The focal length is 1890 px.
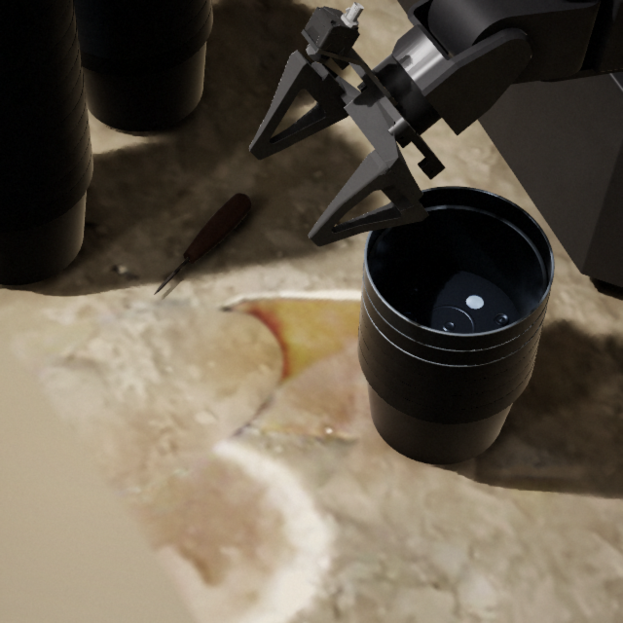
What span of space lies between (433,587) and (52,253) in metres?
0.427

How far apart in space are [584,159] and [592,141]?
0.97 inches

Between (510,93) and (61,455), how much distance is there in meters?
0.511

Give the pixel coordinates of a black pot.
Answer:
[441,279]

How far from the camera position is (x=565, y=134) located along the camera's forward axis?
1.605 m

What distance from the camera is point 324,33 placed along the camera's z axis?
1.239 meters

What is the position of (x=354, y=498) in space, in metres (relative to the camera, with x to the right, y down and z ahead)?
(0.035, 0.150, 1.519)

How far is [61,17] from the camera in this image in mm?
1420

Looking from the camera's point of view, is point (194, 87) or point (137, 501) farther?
point (194, 87)

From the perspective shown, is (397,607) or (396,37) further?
(396,37)

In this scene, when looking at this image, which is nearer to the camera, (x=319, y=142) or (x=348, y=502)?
(x=348, y=502)

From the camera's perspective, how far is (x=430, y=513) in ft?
4.977

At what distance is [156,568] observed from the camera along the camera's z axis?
146.4 centimetres

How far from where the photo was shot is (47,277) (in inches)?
63.73

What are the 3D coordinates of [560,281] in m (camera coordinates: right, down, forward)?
(0.221, -0.026, 1.679)

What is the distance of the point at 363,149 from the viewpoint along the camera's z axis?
1758mm

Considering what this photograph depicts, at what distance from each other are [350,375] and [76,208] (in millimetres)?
269

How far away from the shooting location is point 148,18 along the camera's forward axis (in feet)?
5.301
